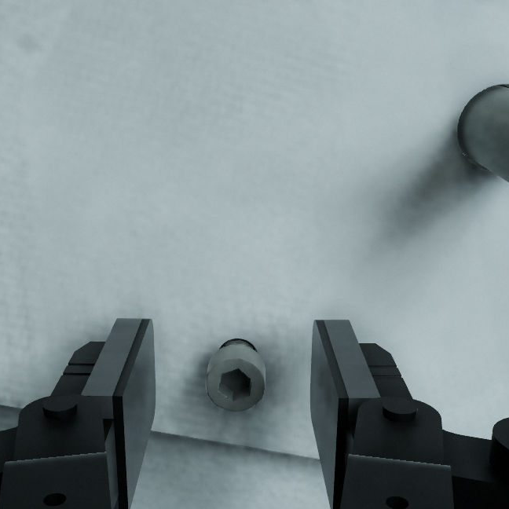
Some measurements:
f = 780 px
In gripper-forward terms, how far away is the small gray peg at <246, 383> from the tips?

Looks like 0.010m.

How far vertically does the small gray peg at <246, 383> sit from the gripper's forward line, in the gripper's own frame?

It's 0.007m down.

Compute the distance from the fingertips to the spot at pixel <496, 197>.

approx 0.065m

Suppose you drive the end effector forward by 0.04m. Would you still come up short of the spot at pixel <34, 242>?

No.

